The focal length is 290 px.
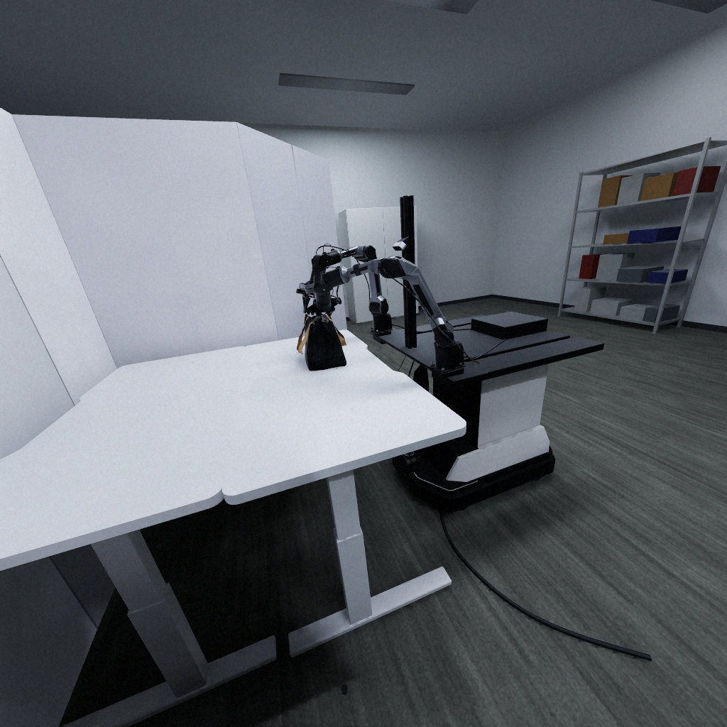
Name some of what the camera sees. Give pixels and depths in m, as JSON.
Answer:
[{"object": "black bag", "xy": [317, 347], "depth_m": 1.198}]

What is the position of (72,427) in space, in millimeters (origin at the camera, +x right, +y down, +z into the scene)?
(-921, 201, 931)

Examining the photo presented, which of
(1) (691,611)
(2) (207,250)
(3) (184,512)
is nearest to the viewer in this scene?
(3) (184,512)

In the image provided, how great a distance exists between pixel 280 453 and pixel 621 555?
1383 millimetres

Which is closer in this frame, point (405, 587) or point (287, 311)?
point (405, 587)

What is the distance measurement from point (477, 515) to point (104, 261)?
2099 mm

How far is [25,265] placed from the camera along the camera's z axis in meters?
1.05

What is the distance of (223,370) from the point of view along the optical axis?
1308mm

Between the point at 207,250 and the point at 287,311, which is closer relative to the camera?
the point at 207,250

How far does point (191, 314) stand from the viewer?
5.100ft

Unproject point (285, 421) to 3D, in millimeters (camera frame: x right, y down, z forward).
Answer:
(-225, 168, 852)

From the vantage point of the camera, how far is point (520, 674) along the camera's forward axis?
2.807 ft

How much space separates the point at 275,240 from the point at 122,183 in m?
0.68

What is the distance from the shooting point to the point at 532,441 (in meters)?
1.46

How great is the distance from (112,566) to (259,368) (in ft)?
2.54

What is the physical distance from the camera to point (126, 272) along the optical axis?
1408mm

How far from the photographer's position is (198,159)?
53.75 inches

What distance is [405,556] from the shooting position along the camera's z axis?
121.1cm
